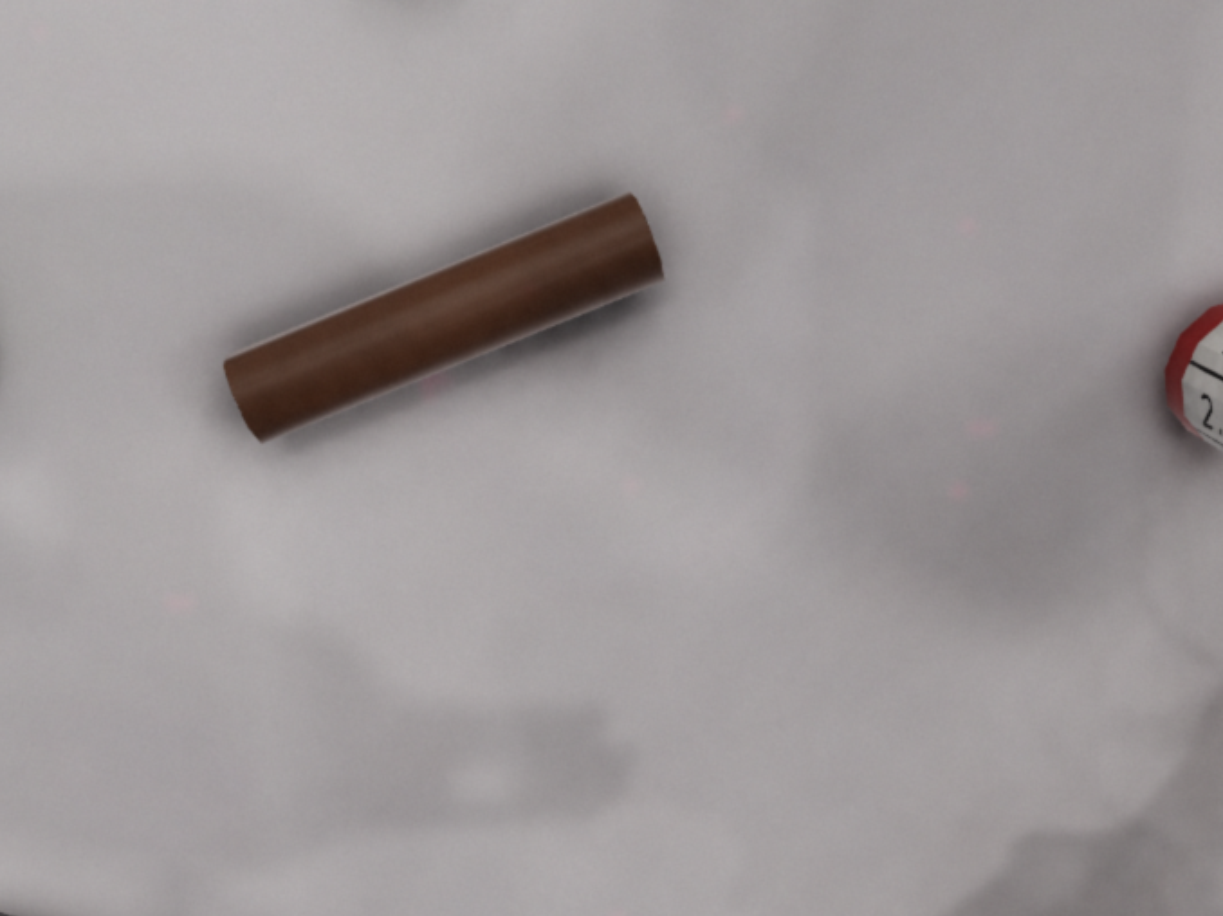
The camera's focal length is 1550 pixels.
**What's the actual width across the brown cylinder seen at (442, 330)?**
~2 cm

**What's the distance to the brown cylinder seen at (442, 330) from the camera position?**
~29 cm

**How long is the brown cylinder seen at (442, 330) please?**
~8 cm

